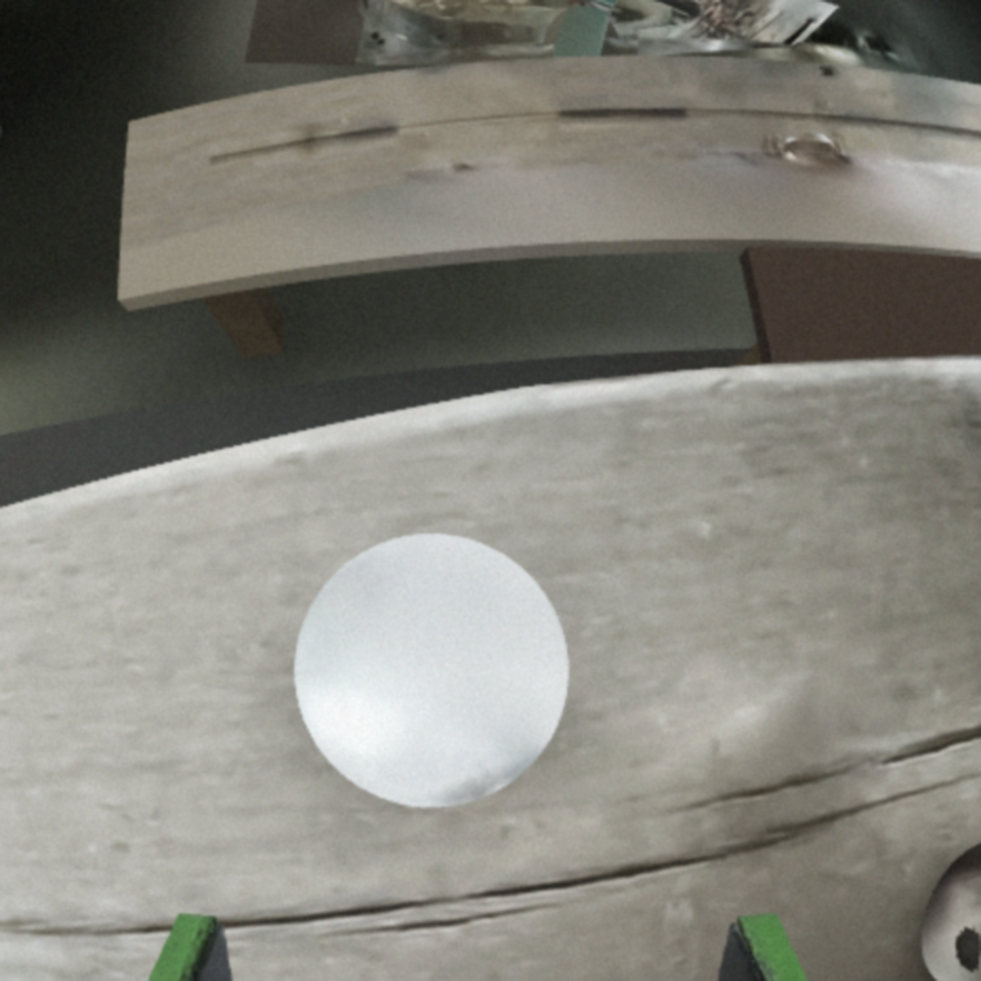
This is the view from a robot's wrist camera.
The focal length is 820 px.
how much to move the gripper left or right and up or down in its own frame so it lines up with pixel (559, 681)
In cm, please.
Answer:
You'd move 2.2 cm to the right and 2.2 cm up.
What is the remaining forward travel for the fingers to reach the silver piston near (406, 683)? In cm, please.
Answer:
Around 6.1 cm to go.
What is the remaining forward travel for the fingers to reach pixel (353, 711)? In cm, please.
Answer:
Around 6.1 cm to go.
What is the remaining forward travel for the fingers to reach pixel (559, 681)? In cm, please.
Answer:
Around 6.7 cm to go.
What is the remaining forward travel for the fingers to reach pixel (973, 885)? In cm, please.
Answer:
Around 9.1 cm to go.
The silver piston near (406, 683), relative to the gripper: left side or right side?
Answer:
Left.
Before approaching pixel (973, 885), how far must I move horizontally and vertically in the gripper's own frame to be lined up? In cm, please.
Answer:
To line the gripper up with pixel (973, 885) in its own frame, it should move 18.9 cm to the right and 7.6 cm down.
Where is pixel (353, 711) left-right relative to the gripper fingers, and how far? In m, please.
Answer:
Maybe 0.029 m to the left.
